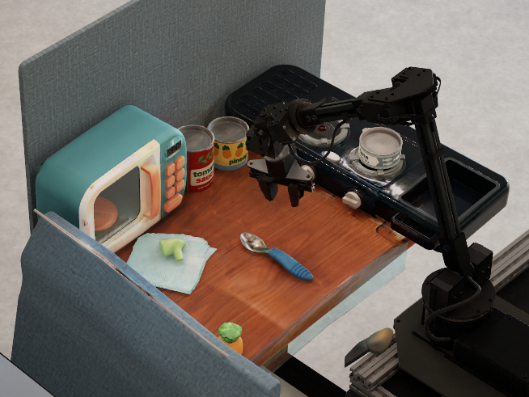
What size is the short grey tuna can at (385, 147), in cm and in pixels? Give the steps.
Physical size: about 6.4 cm
Endpoints: (359, 146), (401, 149)
Apparent size = sqrt((401 - 359)^2 + (149 - 146)^2) = 42 px
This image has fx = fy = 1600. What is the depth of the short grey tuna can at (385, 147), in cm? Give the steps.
Depth = focal length * physical size / apparent size = 1600 * 6.4 / 42 = 243.8 cm
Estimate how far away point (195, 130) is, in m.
2.472
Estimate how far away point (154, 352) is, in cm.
215.2
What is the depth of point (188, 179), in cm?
245.8
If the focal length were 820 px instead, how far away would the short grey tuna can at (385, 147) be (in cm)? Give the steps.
Depth = focal length * physical size / apparent size = 820 * 6.4 / 42 = 125.0 cm
